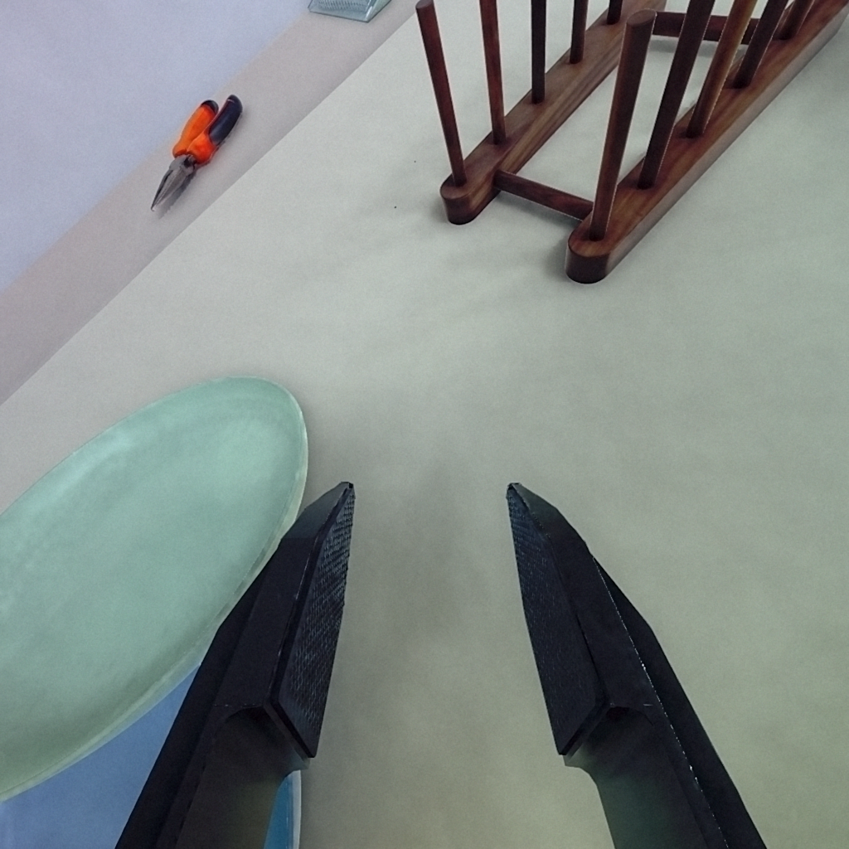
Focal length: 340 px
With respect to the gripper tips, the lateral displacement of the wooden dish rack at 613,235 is nine centimetres to the right.
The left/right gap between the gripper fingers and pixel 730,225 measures fifteen centimetres to the right.
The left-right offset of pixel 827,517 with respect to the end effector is fourteen centimetres to the right.
